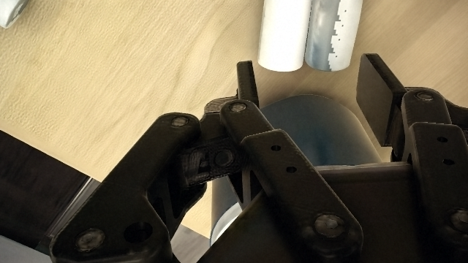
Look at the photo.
Along the gripper's pointing direction, point (225, 25) lies ahead of the fingertips by one hundred twenty-five millimetres.
From the hand's current position, point (76, 4) is to the left.
Projected onto the approach axis, the distance from the fingertips to point (267, 72) comes to one hundred twenty-five millimetres.
The side offset from the fingertips to point (225, 25) works out to thirty-two millimetres left.
